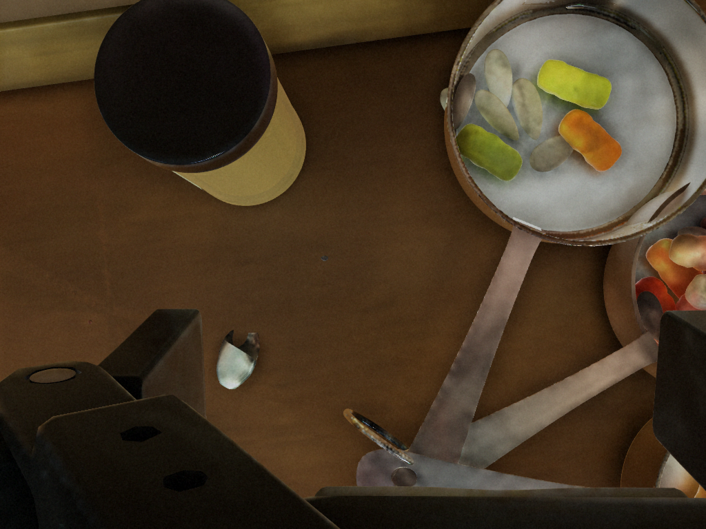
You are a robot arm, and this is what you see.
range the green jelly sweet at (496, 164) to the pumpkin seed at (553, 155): 2.0 cm
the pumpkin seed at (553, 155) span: 1.4 cm
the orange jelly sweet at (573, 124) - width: 1.1 cm
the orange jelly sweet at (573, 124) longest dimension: 2.2 cm
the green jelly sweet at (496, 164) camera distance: 26.4 cm
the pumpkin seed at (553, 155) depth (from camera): 26.7 cm
